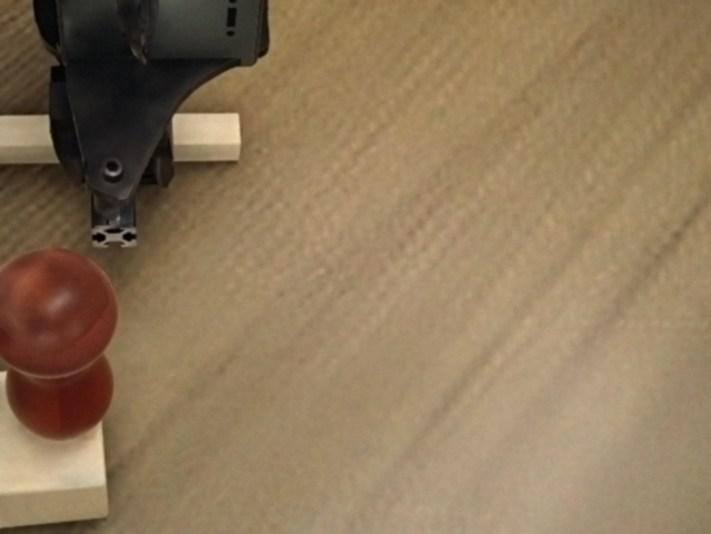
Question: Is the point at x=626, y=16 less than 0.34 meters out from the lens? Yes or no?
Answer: No

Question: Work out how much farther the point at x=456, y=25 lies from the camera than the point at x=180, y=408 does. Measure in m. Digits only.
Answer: 0.062

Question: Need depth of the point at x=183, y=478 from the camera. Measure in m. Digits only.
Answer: 0.393

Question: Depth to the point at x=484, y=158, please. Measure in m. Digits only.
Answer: 0.445

